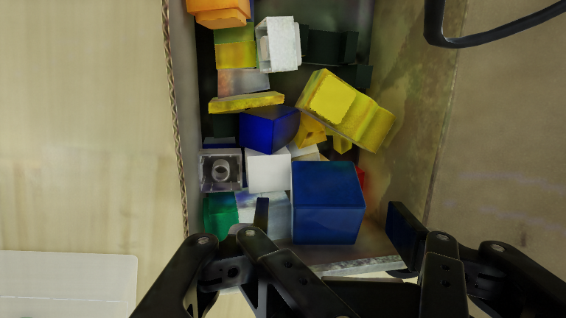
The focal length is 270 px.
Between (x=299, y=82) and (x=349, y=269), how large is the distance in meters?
0.16

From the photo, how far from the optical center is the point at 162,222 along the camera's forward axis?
0.869 ft

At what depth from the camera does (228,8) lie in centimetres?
15.6

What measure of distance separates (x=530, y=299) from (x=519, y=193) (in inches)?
2.93

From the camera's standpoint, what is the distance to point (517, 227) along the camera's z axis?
5.95 inches

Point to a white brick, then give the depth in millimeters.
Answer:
[273, 57], 171 millimeters

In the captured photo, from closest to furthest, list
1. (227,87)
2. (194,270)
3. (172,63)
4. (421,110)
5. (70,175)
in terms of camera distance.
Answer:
1. (194,270)
2. (172,63)
3. (421,110)
4. (227,87)
5. (70,175)

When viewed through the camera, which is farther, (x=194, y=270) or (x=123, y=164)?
(x=123, y=164)

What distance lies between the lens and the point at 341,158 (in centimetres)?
27.8

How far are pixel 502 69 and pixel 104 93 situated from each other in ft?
0.89

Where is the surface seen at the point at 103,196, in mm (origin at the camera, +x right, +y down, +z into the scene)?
(-162, 34, 247)

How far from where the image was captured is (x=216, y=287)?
0.11m

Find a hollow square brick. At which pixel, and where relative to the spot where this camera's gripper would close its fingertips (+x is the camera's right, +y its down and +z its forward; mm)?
(212, 171), offset (-80, -21, 34)

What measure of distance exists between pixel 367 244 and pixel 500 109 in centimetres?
12.6

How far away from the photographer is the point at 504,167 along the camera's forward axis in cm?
15.0

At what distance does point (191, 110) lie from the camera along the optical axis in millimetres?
185

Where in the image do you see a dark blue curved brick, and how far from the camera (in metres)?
[265,124], 0.198 metres

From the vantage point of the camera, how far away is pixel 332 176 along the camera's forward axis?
20.0cm

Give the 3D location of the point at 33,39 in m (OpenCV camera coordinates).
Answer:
(-0.186, -0.089, 0.204)

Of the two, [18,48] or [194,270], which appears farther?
[18,48]

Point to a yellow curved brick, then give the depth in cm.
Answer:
(327,92), 19.0 cm
